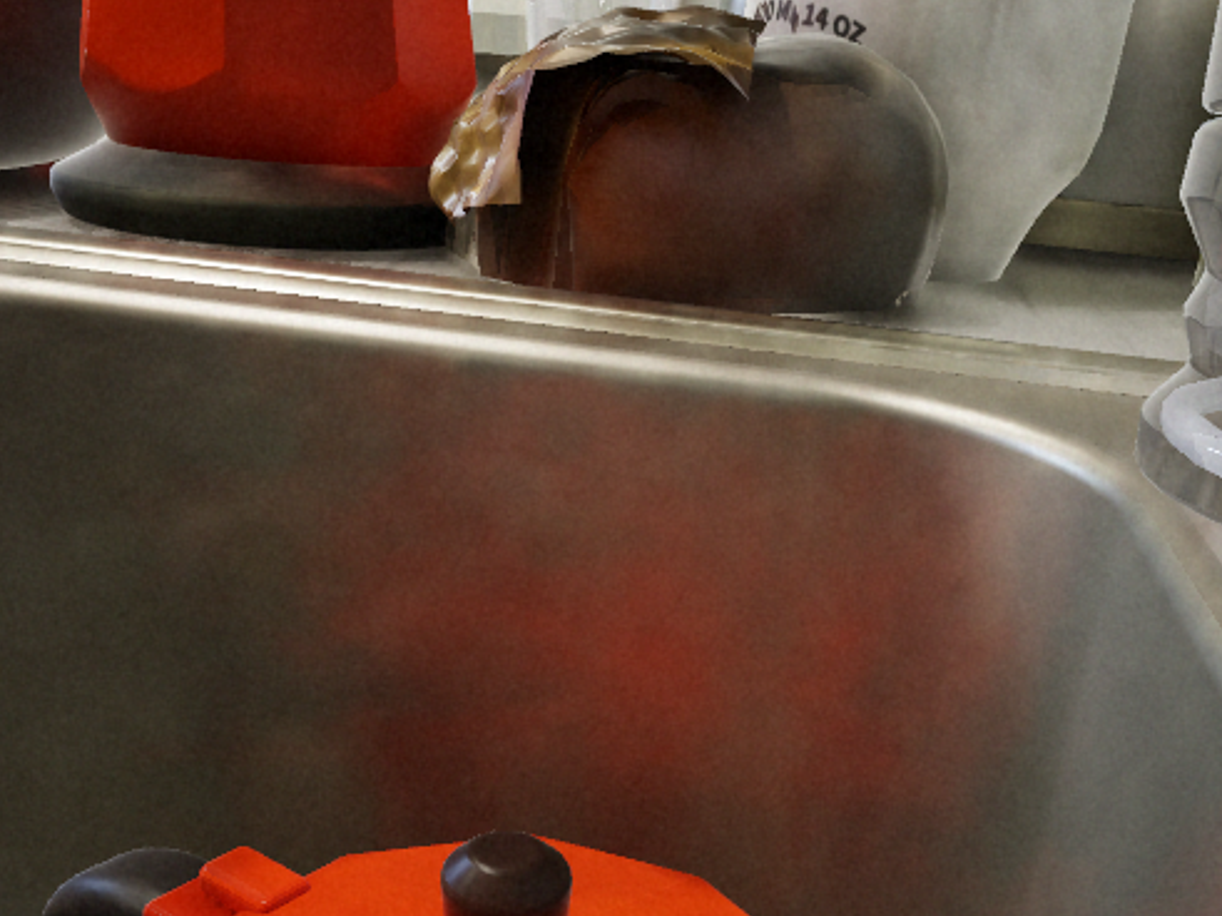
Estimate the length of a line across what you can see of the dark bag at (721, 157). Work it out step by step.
Real size ≈ 11.0 cm
Endpoints: (450, 126), (947, 184)
Apparent size = sqrt((947 - 450)^2 + (184 - 126)^2) = 500 px
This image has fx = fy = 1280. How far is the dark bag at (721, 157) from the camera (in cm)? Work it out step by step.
Depth = focal length * real size / apparent size = 1280 * 11.0 / 500 = 28.2 cm
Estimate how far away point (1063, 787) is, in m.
0.19
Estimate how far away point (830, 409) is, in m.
0.22
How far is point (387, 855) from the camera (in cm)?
22.5
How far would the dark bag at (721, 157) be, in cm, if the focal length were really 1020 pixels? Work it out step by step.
Depth = focal length * real size / apparent size = 1020 * 11.0 / 500 = 22.4 cm
